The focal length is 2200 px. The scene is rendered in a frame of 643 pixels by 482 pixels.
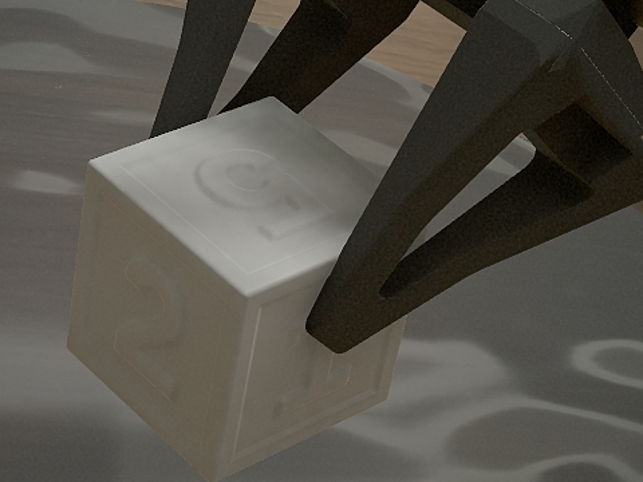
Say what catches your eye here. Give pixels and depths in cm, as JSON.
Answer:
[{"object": "white block", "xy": [160, 221], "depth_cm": 43.7}]

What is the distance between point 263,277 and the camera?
42.7cm

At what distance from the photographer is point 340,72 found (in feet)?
1.626

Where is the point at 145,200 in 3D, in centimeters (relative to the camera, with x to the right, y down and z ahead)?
(-3.5, -0.8, 44.1)

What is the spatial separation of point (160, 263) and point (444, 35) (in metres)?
0.310

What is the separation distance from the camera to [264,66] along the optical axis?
1.604 feet

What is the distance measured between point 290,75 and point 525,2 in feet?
0.278

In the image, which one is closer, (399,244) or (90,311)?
(399,244)

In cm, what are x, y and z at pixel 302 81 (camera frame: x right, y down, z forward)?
(-0.4, -3.5, 48.7)

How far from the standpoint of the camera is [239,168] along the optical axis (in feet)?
1.496

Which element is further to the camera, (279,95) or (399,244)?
(279,95)

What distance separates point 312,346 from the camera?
1.474 ft

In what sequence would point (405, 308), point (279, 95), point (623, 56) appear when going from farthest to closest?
point (279, 95), point (405, 308), point (623, 56)

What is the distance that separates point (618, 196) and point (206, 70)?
9.0cm

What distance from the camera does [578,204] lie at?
45.4 cm

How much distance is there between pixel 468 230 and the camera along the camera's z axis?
45.4cm

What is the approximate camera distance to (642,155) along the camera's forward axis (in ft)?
1.472
